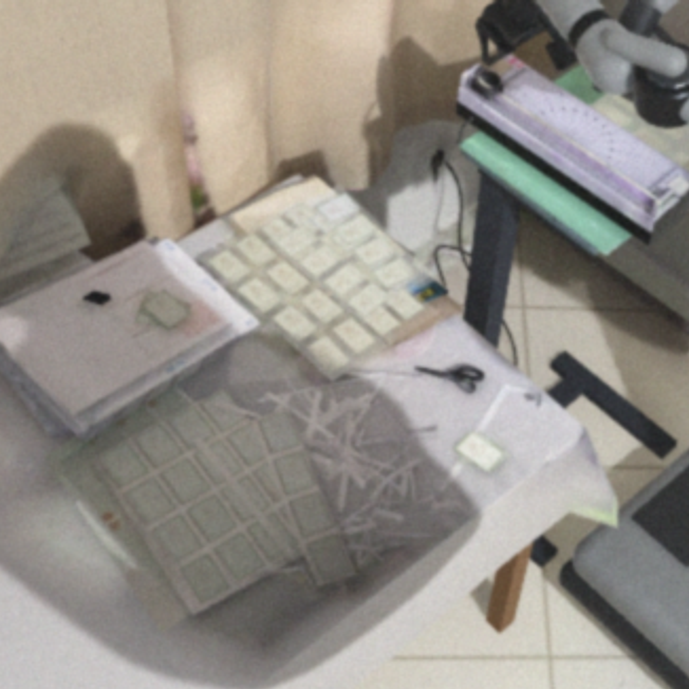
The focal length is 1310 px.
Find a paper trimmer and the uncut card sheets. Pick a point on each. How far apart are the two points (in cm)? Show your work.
Paper trimmer: pixel (613, 153), depth: about 198.0 cm
Uncut card sheets: pixel (184, 480), depth: about 193.1 cm
Difference in the image plane: about 80.2 cm
Depth difference = 198.0 - 193.1 = 4.9 cm
Distance = sqrt(difference in the image plane^2 + depth difference^2) = sqrt(80.2^2 + 4.9^2) = 80.3 cm
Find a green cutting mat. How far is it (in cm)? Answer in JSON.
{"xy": [607, 235], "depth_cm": 196.8}
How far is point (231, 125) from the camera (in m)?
2.151
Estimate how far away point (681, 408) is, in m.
2.989
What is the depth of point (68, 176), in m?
2.010
